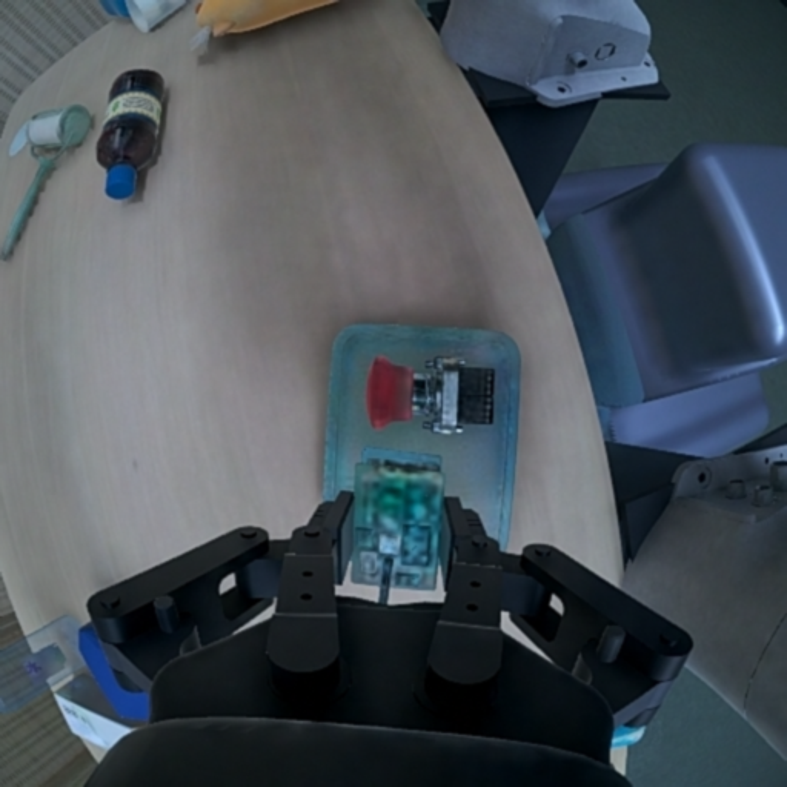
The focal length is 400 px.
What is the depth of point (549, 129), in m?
0.330
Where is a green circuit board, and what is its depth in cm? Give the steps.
Location: (411, 524)
Edge pixels: (353, 523), (440, 530)
Span in the image = √((440 - 353)² + (530 - 523)²) = 87 px
Physical span ≈ 3.3 cm
Depth = focal length × physical span / span in the image = 400 × 3.3 / 87 = 15.2 cm
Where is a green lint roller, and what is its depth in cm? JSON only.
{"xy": [57, 122], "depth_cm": 26.1}
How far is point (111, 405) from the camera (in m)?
0.287
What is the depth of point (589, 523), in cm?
24.9
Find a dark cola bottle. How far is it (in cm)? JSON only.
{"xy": [134, 114], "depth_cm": 24.9}
